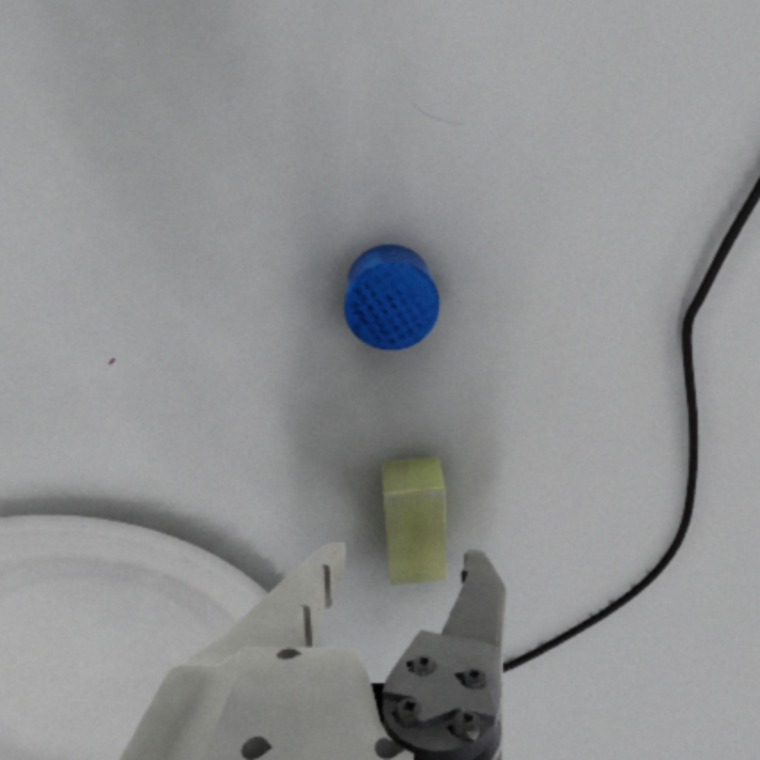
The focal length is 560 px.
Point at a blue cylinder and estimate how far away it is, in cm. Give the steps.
Pixel: (382, 289)
Endpoints: (391, 244), (391, 349)
Apparent span = 349 - 244 = 105 px
True span ≈ 3.1 cm
Depth = focal length * true span / apparent span = 560 * 3.1 / 105 = 16.5 cm
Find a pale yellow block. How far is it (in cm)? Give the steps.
Pixel: (418, 493)
Endpoints: (411, 458), (420, 581)
Apparent span = sqrt((420 - 411)^2 + (581 - 458)^2) = 123 px
True span ≈ 4.3 cm
Depth = focal length * true span / apparent span = 560 * 4.3 / 123 = 19.6 cm
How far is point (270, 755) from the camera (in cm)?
8.6
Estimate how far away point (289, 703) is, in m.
0.095
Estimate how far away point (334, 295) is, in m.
0.175
